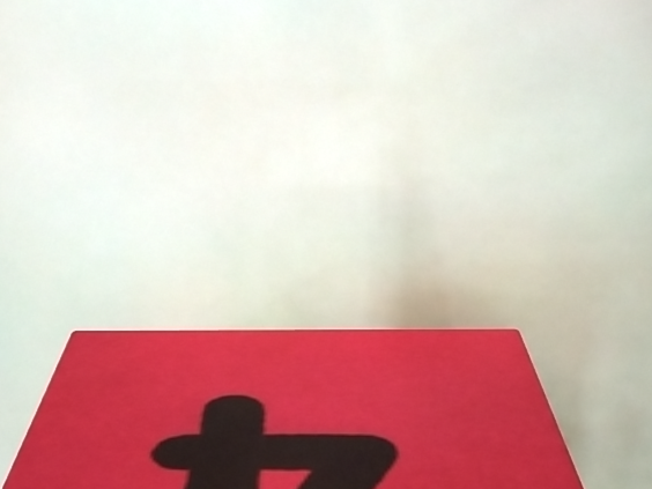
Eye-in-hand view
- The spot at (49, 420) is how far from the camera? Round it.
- 10 centimetres
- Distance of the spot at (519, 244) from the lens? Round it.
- 20 centimetres
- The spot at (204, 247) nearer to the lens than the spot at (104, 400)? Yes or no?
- No
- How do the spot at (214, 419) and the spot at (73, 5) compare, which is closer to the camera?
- The spot at (214, 419)
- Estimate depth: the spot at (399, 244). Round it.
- 20 centimetres
